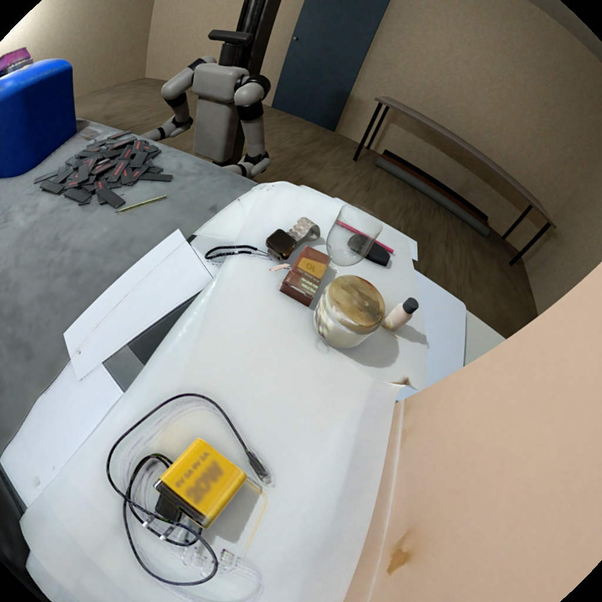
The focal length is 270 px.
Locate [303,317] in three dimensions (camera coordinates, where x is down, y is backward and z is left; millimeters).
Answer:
(19, -312, -2)

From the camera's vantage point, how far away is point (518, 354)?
0.131 metres

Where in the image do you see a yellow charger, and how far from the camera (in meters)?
(214, 475), 0.169 meters

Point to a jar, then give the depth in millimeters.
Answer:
[361, 302], 280 millimeters

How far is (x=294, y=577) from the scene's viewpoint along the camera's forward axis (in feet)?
0.393

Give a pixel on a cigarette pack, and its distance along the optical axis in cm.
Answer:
(313, 268), 33.6 cm

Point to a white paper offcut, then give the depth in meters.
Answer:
(125,297), 0.281 meters

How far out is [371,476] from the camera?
0.170 m

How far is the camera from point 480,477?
0.341 feet

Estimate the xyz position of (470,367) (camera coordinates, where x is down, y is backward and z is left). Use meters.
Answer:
(0.051, -0.176, -0.128)

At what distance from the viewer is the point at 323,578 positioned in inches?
4.17

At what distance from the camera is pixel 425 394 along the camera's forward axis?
0.219m

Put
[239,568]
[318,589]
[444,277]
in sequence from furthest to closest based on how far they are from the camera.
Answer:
[444,277], [239,568], [318,589]

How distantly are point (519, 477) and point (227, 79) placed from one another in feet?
3.600

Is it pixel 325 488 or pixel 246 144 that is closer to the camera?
pixel 325 488

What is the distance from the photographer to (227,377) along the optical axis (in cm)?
24.8

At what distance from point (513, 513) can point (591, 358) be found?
0.079 m

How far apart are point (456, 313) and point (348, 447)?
31.5cm

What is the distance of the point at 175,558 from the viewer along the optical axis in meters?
0.136

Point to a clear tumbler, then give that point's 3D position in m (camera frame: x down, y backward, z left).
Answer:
[364, 229], at (-0.099, -0.365, -0.089)

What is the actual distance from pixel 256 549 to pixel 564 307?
27.9cm

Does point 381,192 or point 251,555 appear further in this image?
point 381,192
